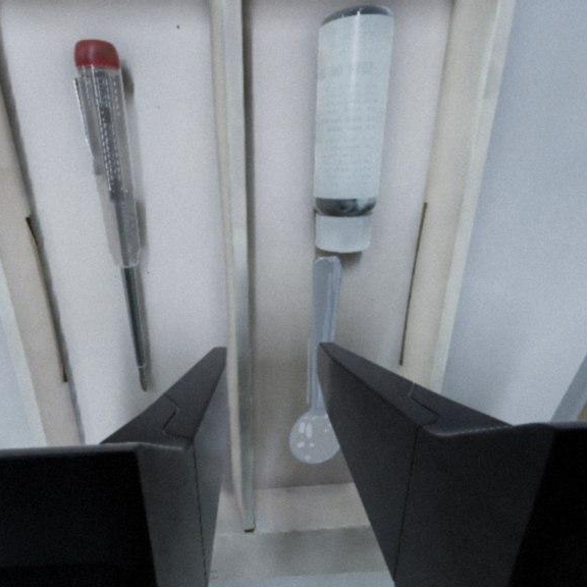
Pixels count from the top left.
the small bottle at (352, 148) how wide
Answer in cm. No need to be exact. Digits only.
2
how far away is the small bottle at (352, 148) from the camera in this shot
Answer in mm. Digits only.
124
